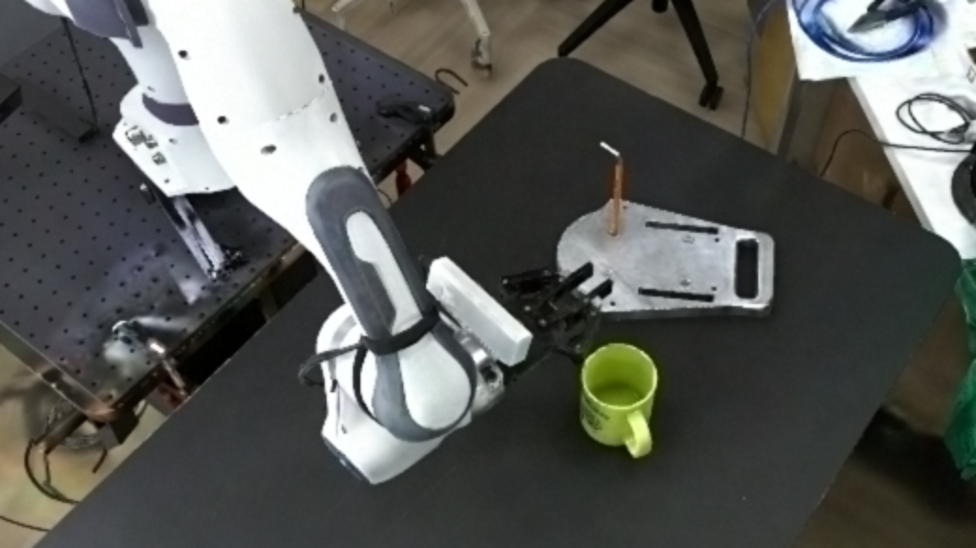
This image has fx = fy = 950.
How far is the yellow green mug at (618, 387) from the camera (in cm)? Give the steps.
True size ≈ 12.0 cm
Endpoints: (613, 444), (622, 343)
Size in pixels = √((622 - 613)² + (444 - 343)²) = 101 px
Distance = focal length × true size / size in pixels = 950 × 12.0 / 101 = 112.9 cm
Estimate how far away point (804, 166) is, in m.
2.201
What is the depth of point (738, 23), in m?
2.639
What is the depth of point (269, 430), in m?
1.145
